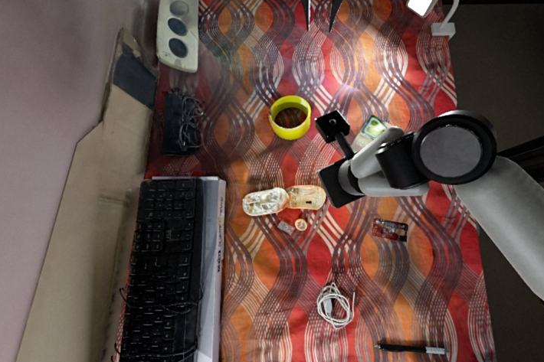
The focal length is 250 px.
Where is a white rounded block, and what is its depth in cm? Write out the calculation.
Location: (171, 34)
Opposite edges: (157, 31), (197, 31)
Span in pixels = 197 - 157 = 40 px
Real span ≈ 9.9 cm
Depth = focal length × real span / span in pixels = 250 × 9.9 / 40 = 61.9 cm
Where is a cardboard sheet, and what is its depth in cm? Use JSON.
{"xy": [89, 219], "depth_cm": 45.7}
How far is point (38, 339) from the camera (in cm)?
37.7
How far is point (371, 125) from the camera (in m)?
0.577
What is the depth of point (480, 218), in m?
0.220
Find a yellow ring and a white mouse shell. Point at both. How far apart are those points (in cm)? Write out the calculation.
Yellow ring: pixel (284, 102), depth ≈ 59.0 cm
White mouse shell: pixel (276, 195), depth ≈ 55.0 cm
Offset across the image ≈ 21.8 cm
Depth offset = 59.0 - 55.0 = 4.0 cm
Total distance = √(offset across the image² + depth offset²) = √(21.8² + 4.0²) = 22.2 cm
